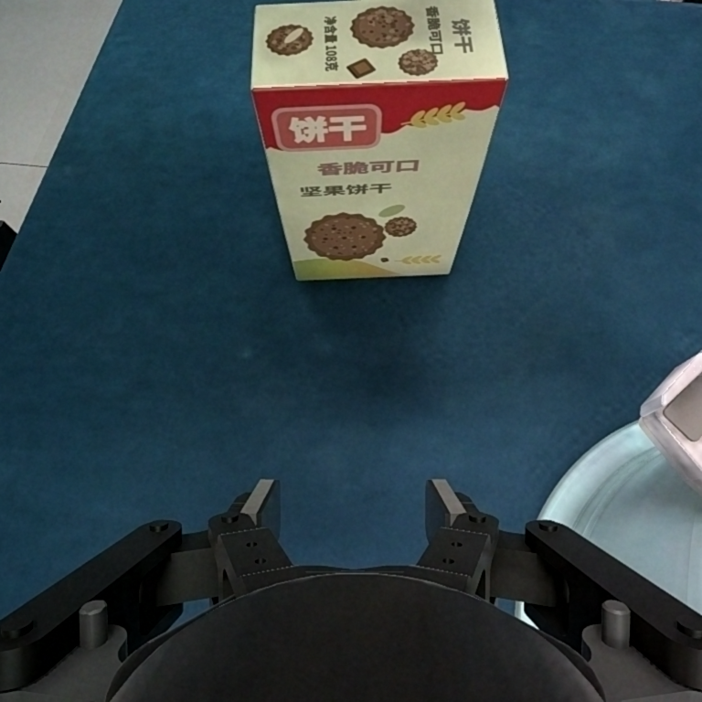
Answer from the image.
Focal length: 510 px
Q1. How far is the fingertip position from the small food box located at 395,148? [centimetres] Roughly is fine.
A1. 15 centimetres

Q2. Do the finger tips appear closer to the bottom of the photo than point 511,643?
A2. no

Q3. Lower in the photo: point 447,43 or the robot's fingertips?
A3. the robot's fingertips

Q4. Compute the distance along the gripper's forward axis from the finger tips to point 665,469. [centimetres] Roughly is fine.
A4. 4 centimetres

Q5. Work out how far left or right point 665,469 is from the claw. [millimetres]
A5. right 138 millimetres

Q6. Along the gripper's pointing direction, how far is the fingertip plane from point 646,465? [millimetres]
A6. 71 millimetres

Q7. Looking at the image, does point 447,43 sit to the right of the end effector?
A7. yes

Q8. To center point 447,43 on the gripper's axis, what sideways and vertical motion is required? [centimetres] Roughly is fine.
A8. right 4 centimetres, up 18 centimetres

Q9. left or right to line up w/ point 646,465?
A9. right

